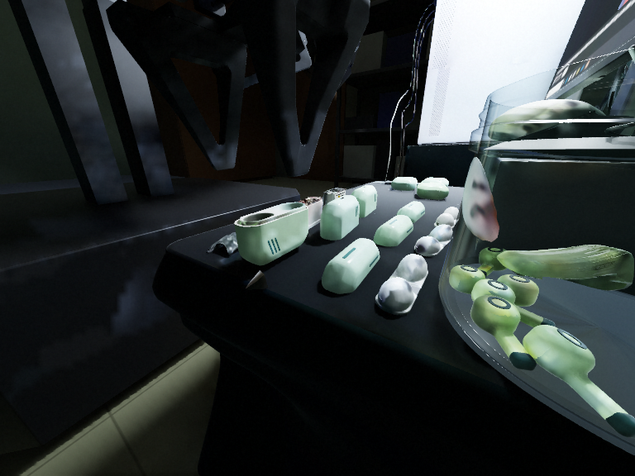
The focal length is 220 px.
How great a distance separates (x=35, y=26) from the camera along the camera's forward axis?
33.9 cm

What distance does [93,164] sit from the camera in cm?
42.1

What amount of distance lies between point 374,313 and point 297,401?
3.24 inches

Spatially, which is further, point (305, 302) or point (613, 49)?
point (613, 49)

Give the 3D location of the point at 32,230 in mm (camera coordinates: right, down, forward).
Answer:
(-386, -11, 299)

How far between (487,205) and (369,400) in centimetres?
9.3

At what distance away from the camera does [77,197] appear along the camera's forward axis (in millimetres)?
501

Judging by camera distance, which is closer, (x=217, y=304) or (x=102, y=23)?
(x=217, y=304)

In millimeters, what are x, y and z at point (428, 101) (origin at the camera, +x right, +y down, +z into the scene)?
(244, -300, 484)

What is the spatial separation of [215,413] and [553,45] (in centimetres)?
72.7

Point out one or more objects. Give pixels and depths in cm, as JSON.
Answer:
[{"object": "pale green case", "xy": [435, 192], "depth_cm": 33.2}, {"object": "pale green bottom shell", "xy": [260, 244], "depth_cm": 12.9}, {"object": "lid insert", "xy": [401, 300], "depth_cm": 10.2}, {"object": "pale green casing", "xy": [359, 267], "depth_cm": 12.4}]

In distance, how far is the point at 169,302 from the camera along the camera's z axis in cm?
15.6

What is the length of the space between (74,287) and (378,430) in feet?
1.08

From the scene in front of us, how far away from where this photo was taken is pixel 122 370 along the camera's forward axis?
0.30 m

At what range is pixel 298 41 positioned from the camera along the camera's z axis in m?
0.27

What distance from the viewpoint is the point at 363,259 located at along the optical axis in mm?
131

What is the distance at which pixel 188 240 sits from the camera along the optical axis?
186 millimetres

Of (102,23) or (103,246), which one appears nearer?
(103,246)
